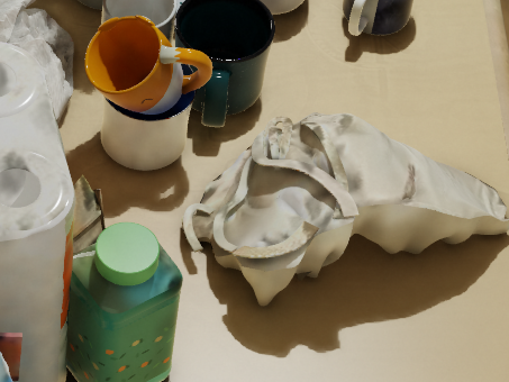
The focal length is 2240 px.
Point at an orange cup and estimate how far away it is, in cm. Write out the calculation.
Position in the image: (129, 55)
Edge pixels: (93, 37), (185, 94)
Apparent span = √((185 - 93)² + (94 - 37)²) = 108 px
True span ≈ 11.2 cm
Depth = focal length × true span / apparent span = 2240 × 11.2 / 108 = 232.3 cm
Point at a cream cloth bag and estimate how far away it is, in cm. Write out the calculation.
Position in the image: (262, 188)
Edge pixels: (185, 237), (435, 161)
Apparent span = √((435 - 185)² + (237 - 161)²) = 261 px
True span ≈ 26.1 cm
Depth = focal length × true span / apparent span = 2240 × 26.1 / 261 = 224.0 cm
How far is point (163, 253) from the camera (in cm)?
203.7
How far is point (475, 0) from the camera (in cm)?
249.2
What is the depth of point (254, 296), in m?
2.22
